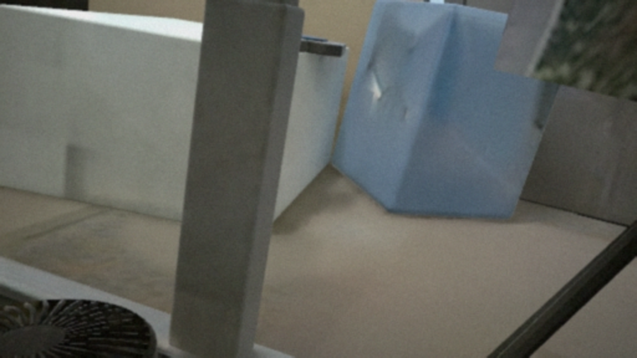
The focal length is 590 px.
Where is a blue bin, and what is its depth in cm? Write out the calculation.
Position in the image: (409, 112)
Edge pixels: (420, 214), (477, 8)
Apparent span = √((477 − 420)² + (214 − 8)²) = 214 px
Real span ≈ 44.2 cm
Distance from the camera = focal length × real span ÷ apparent span = 590 × 44.2 ÷ 214 = 121.9 cm
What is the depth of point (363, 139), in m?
1.434
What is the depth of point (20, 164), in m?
1.050
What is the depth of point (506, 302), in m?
0.948
